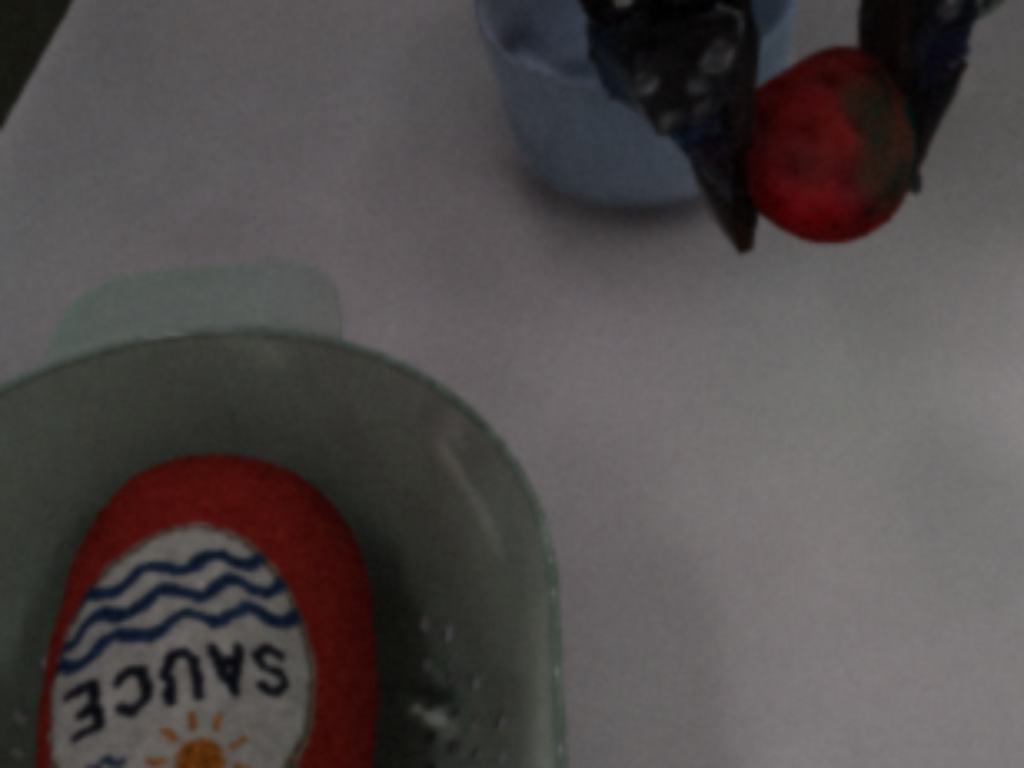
(1) I'm wondering whether the red strawberry seen at [806, 161] is less wide than 2.6 cm.
A) No B) Yes
Solution: A) No
(2) Please report the distance between the lens and the red strawberry seen at [806, 161].
A) 64.5 cm B) 33.4 cm
Solution: B) 33.4 cm
